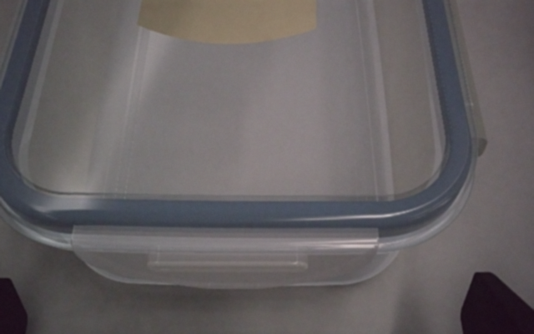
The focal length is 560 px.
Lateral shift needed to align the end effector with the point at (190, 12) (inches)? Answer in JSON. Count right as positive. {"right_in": -0.4}
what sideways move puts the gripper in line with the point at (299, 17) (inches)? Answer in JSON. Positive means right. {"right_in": 0.5}
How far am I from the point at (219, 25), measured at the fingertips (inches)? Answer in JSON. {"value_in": 2.1}
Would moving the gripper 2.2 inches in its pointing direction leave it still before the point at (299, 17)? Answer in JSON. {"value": false}
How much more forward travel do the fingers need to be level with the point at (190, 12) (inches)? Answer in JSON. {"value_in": 1.5}
